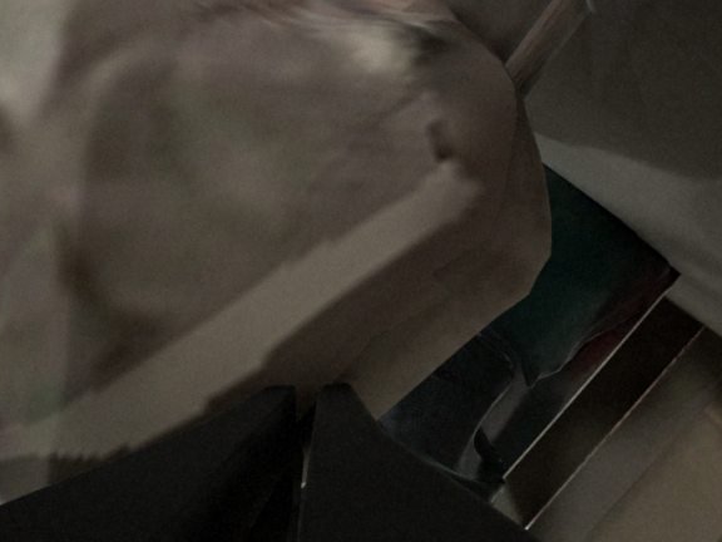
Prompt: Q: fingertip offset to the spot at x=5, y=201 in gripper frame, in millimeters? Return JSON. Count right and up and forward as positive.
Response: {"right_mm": -53, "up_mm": 30, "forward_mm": 18}

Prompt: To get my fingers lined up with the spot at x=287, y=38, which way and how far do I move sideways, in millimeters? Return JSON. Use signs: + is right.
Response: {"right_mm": -5}

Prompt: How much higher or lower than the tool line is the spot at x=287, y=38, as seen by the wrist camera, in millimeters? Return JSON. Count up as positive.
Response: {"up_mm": 56}

